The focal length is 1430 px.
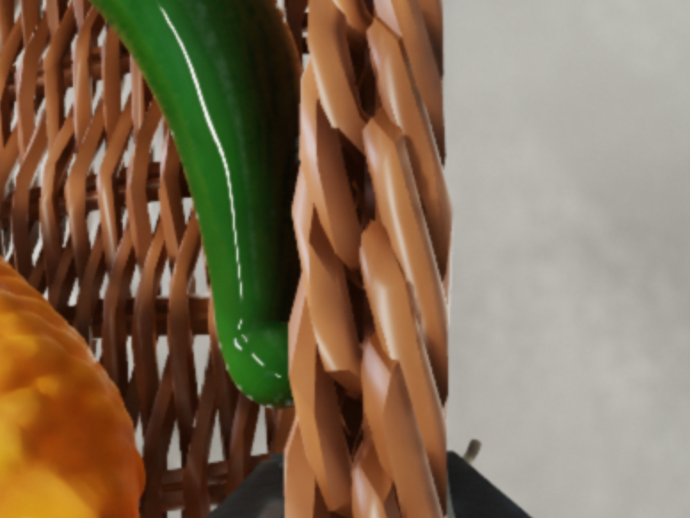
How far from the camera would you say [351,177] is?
0.401ft

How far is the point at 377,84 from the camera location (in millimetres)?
121

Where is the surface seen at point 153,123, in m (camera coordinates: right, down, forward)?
(-0.026, -0.019, 0.198)

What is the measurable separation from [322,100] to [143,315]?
0.232 feet

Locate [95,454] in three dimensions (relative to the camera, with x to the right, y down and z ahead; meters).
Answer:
(-0.026, 0.020, 0.149)

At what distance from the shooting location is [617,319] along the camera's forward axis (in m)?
0.243

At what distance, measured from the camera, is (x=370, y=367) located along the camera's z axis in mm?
109

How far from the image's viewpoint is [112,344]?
7.28 inches

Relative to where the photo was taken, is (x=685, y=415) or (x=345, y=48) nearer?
(x=345, y=48)

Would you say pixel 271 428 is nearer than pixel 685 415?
Yes

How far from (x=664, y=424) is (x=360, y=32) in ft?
0.422

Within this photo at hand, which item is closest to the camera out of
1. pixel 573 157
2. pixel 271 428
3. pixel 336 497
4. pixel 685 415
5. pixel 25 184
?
pixel 336 497

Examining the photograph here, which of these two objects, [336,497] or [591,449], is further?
[591,449]

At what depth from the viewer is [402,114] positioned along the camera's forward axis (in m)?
0.117

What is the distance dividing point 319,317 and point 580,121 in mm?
159

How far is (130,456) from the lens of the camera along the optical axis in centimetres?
15.6

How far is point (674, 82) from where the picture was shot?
254mm

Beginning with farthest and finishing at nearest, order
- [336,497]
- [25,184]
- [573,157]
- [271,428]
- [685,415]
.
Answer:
1. [573,157]
2. [685,415]
3. [25,184]
4. [271,428]
5. [336,497]

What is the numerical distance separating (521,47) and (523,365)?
6.4cm

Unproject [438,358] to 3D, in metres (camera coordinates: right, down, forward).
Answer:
(0.007, 0.008, 0.110)

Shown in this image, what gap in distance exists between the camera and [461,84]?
0.277 m

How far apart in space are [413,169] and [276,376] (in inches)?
1.92

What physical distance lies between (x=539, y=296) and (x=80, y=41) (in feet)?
0.305
